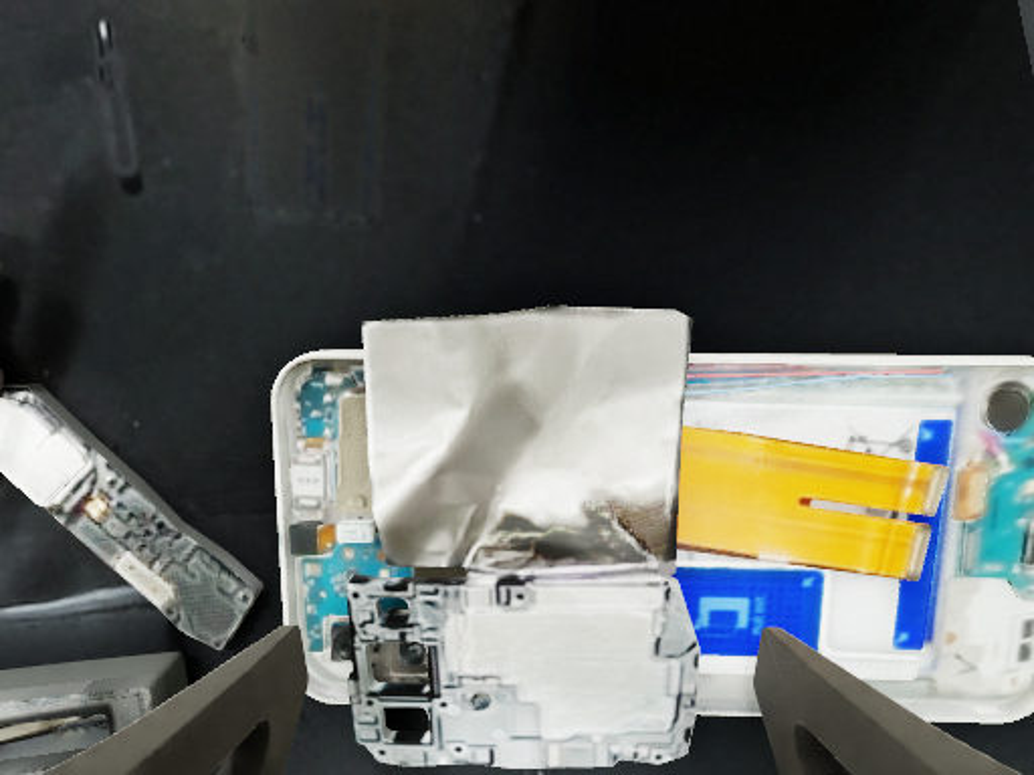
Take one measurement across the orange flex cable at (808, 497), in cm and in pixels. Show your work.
Real size ≈ 2.5 cm
Opposite edges: (800, 566), (816, 444)
Size in pixels = √((816 − 800)² + (566 − 444)²) = 123 px
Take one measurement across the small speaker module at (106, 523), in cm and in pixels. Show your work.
Real size ≈ 1.9 cm
Opposite edges: (86, 546), (145, 481)
Size in pixels = √((145 − 86)² + (546 − 481)²) = 88 px
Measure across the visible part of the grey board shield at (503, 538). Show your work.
Real size ≈ 5.7 cm
Opposite edges: (382, 541), (676, 535)
Size in pixels = √((676 − 382)² + (541 − 535)²) = 294 px
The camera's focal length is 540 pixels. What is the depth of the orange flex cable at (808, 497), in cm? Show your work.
Distance from the camera = focal length × real size / size in pixels = 540 × 2.5 / 123 = 11.0 cm
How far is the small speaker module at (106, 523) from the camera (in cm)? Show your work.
Distance from the camera = focal length × real size / size in pixels = 540 × 1.9 / 88 = 11.7 cm
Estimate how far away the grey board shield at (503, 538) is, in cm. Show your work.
Distance from the camera = focal length × real size / size in pixels = 540 × 5.7 / 294 = 10.5 cm
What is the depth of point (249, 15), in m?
0.108
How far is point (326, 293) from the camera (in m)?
0.115
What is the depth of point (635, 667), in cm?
11.2
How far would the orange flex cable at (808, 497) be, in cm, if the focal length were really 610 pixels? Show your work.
Distance from the camera = focal length × real size / size in pixels = 610 × 2.5 / 123 = 12.4 cm
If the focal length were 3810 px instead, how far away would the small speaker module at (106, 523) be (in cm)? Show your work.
Distance from the camera = focal length × real size / size in pixels = 3810 × 1.9 / 88 = 82.3 cm
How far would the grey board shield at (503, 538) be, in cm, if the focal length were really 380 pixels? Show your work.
Distance from the camera = focal length × real size / size in pixels = 380 × 5.7 / 294 = 7.4 cm
